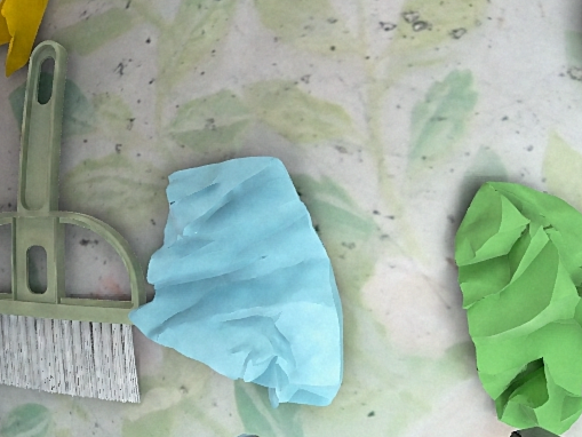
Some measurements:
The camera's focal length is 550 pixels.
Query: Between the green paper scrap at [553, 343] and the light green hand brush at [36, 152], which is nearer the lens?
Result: The green paper scrap is nearer.
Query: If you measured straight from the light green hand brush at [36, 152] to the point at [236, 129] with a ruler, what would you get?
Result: Roughly 9.4 centimeters.
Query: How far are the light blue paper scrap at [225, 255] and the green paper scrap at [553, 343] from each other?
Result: Somewhere around 12.8 centimeters.
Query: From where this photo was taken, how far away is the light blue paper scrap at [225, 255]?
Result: Its depth is about 20.5 centimeters.
